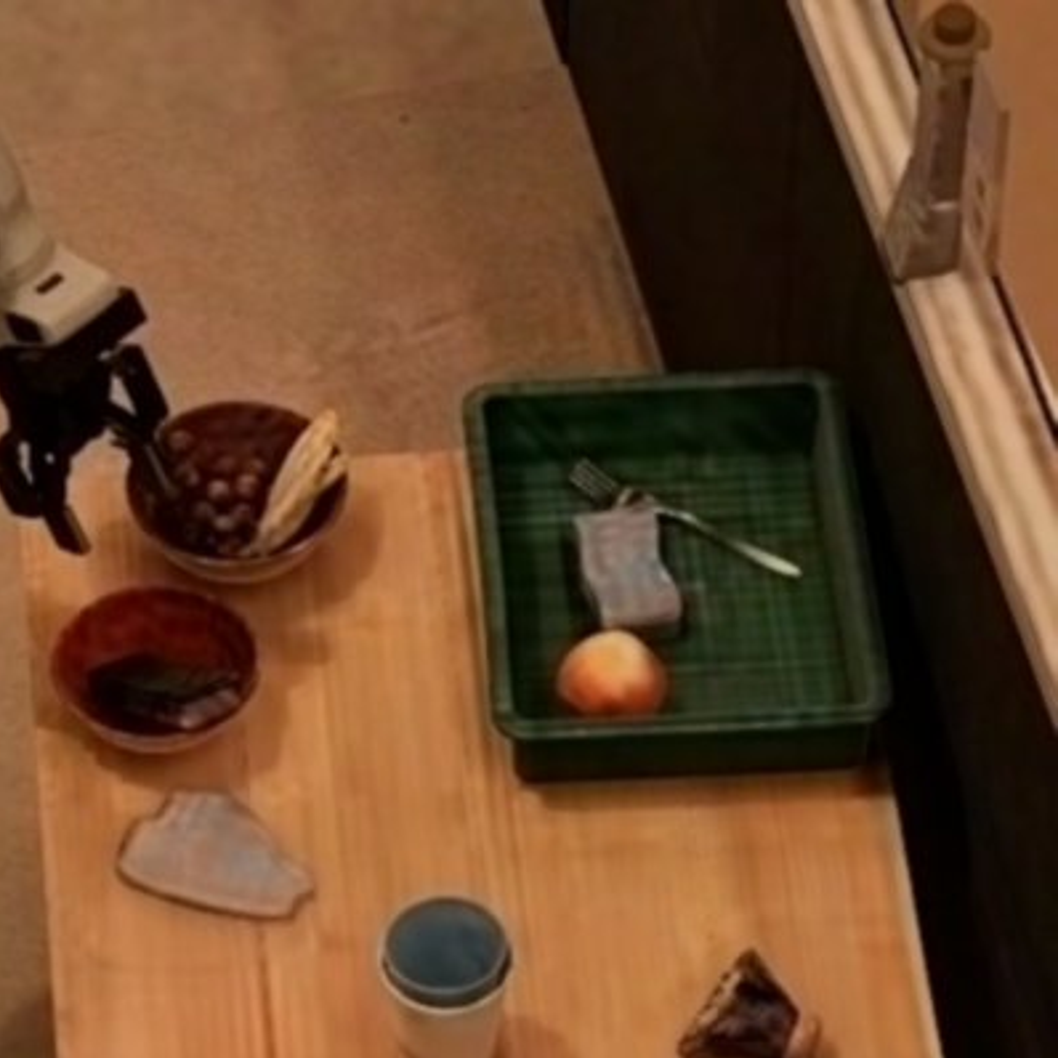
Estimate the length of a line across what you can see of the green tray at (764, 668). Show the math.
Physical size ≈ 27.5 cm
Edge pixels: (481, 587), (871, 564)
Size in pixels = sqrt((871 - 481)^2 + (587 - 564)^2) = 391 px
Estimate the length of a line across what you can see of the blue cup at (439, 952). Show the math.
Physical size ≈ 8.3 cm
Edge pixels: (382, 952), (507, 952)
Size in pixels = 507 - 382 = 125 px
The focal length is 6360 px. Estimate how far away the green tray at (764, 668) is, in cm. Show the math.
Distance from the camera = focal length * physical size / size in pixels = 6360 * 27.5 / 391 = 447.3 cm
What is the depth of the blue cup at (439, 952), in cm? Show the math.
Distance from the camera = focal length * physical size / size in pixels = 6360 * 8.3 / 125 = 422.3 cm
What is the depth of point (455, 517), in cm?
462.0
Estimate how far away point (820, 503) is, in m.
4.60
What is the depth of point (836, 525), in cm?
453.2
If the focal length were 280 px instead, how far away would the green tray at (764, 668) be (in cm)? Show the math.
Distance from the camera = focal length * physical size / size in pixels = 280 * 27.5 / 391 = 19.7 cm
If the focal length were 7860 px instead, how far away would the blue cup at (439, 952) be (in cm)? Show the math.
Distance from the camera = focal length * physical size / size in pixels = 7860 * 8.3 / 125 = 521.9 cm
